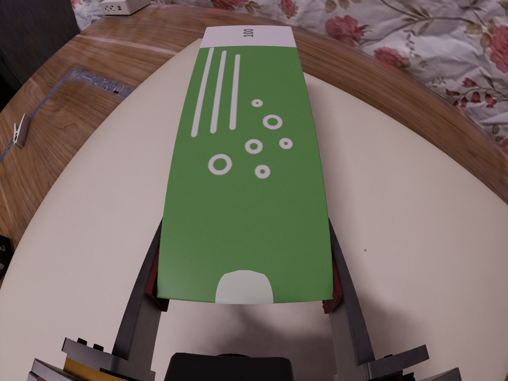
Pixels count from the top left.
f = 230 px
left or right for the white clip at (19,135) From what I can see, left.
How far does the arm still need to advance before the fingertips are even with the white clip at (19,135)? Roughly 16.0 cm.
